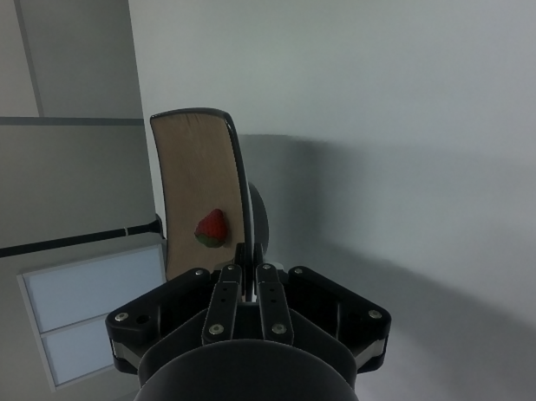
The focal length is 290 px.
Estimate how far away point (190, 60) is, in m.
0.512
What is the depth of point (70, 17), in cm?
113.6
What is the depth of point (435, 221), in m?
0.192
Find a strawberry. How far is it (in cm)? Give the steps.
Position in the image: (214, 236)
Endpoints: (199, 243), (225, 221)
Size in pixels = √((225 - 199)² + (243 - 221)²) = 34 px
Actual size ≈ 3.2 cm
Depth = focal length × actual size / size in pixels = 290 × 3.2 / 34 = 27.3 cm
